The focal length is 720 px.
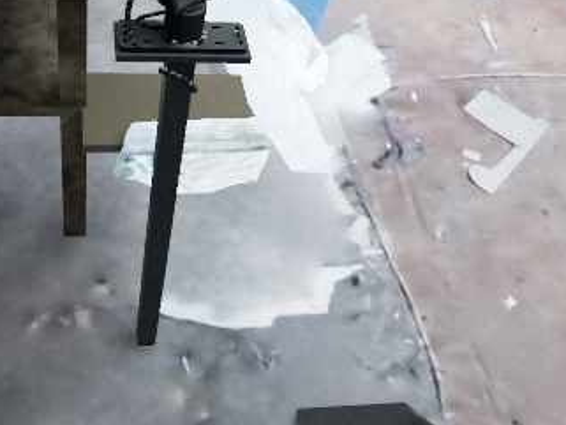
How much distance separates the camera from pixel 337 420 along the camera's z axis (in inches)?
69.46

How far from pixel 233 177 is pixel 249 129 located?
4.36 inches

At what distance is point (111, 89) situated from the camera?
5.353 feet

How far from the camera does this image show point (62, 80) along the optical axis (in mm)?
1503

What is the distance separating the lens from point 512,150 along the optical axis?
102.06 inches

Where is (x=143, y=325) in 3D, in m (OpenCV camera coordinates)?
(-0.338, 0.267, 1.713)

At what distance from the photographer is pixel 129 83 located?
5.430 feet

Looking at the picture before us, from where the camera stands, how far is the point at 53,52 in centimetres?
167.0

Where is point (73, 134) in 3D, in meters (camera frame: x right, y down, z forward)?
(-0.497, -0.184, 1.638)

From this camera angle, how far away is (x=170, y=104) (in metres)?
1.166

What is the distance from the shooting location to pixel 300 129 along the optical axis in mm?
2363

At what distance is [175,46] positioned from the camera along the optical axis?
1058 mm

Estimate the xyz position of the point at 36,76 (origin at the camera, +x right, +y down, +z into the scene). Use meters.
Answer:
(-0.578, -0.318, 1.605)

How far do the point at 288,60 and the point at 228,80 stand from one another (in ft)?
2.427

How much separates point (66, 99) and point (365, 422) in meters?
1.037
